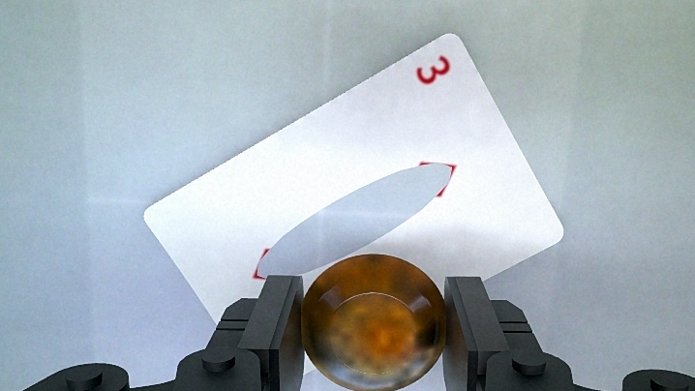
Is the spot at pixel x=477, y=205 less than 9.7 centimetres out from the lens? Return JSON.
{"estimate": false}

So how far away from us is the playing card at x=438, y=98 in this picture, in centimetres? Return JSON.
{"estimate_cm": 18}

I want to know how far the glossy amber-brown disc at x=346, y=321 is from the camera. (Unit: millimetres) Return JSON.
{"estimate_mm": 150}

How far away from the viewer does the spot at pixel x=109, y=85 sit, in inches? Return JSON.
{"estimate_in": 7}

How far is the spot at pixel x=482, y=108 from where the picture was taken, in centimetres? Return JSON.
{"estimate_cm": 18}

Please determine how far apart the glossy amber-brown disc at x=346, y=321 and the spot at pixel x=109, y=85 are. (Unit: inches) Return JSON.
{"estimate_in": 3}

